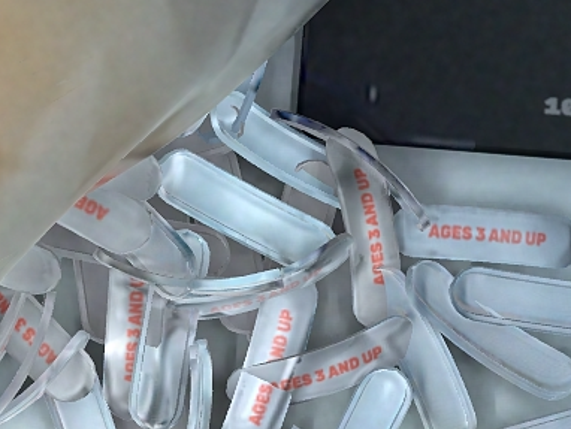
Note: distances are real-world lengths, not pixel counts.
Query: how far away is the spot at pixel (x=153, y=97) from the spot at pixel (x=30, y=347)
Result: 0.127 m
Query: What is the Euclidean distance between the spot at pixel (x=568, y=378) and the spot at pixel (x=435, y=307)?
Result: 0.056 m
Query: For this image, determine the depth of the spot at pixel (x=30, y=347).
Result: 0.782 m
Query: What's the spatial distance between the spot at pixel (x=455, y=226) and the spot at pixel (x=14, y=180)?
Result: 0.194 m
Query: What's the camera depth reading for the spot at pixel (x=435, y=307)?
Result: 0.800 m
Query: Say the depth of the spot at pixel (x=153, y=97).
Result: 0.702 m
